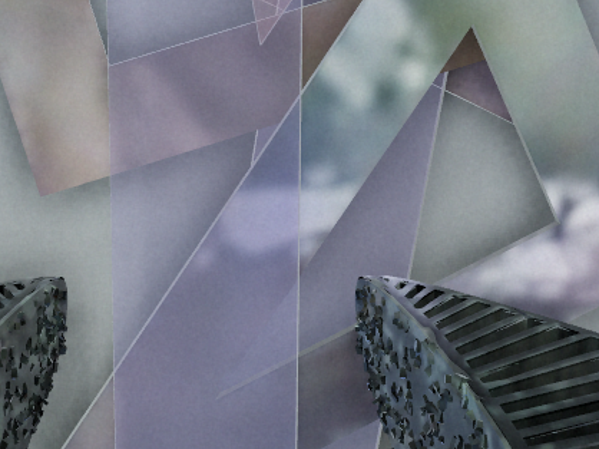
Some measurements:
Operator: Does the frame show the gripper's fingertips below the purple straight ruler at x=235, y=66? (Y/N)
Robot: Y
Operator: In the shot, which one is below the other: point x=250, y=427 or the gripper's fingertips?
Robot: point x=250, y=427
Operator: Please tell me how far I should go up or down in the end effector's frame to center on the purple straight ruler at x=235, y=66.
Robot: up by 3.5 centimetres
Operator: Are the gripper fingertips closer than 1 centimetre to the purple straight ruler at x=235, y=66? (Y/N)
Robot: N
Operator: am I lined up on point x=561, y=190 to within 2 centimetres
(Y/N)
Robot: N
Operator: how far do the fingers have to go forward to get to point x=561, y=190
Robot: 1.3 centimetres
